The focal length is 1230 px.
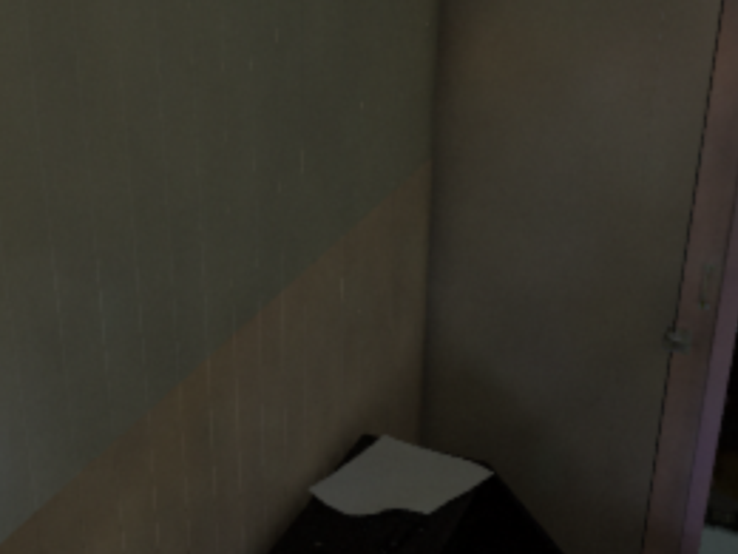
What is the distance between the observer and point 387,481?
2.33 m

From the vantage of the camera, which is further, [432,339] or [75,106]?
[432,339]

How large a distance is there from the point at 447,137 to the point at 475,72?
0.16 metres

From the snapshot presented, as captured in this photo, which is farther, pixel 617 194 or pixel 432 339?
pixel 432 339

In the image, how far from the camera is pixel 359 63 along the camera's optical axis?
218.8 centimetres

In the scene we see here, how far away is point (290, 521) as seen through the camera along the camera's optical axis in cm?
227.5

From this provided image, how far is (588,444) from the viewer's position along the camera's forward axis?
9.188ft

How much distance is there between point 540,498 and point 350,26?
4.320ft

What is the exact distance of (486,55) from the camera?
8.302ft

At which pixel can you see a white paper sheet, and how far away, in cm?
(373, 470), 236.8 cm

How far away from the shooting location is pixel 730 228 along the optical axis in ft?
8.08

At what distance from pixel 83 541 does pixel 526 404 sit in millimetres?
1416

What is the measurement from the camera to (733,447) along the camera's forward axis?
2.64 metres

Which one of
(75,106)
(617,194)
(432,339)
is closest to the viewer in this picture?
(75,106)

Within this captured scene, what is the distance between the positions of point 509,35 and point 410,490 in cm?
93.4

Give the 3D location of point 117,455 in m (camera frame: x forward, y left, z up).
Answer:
(1.653, 0.331, -0.238)

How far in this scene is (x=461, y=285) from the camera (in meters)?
2.77

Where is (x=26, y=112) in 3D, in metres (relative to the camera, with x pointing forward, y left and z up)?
(1.353, 0.362, 0.174)
